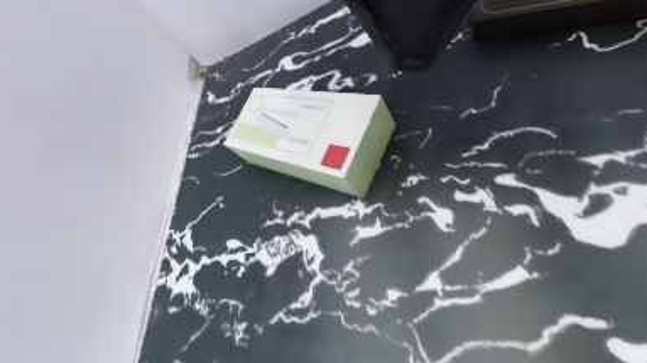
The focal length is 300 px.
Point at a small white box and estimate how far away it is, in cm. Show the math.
Pixel: (301, 120)
Edges: (296, 177), (323, 91)
Size in pixels = sqrt((323 - 296)^2 + (177 - 91)^2) = 90 px
Actual size ≈ 6.0 cm
Depth = focal length * actual size / size in pixels = 300 * 6.0 / 90 = 20.0 cm
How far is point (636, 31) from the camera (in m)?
0.143
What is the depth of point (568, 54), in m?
0.155
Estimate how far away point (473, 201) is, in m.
0.150
